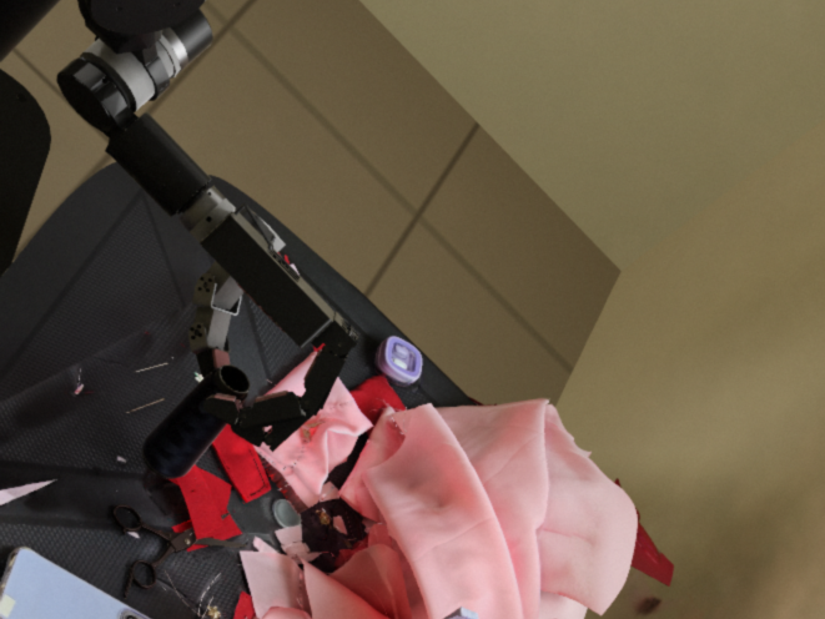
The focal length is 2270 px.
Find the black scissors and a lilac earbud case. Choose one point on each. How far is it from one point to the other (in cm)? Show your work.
Black scissors: at (185, 543), depth ≈ 218.1 cm
Lilac earbud case: at (395, 360), depth ≈ 252.6 cm
Difference across the image ≈ 25.3 cm
Depth difference = 252.6 - 218.1 = 34.5 cm
Distance = √(difference across the image² + depth difference²) = √(25.3² + 34.5²) = 42.8 cm
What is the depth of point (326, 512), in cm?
236.3
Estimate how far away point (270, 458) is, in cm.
231.7
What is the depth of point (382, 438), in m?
2.460
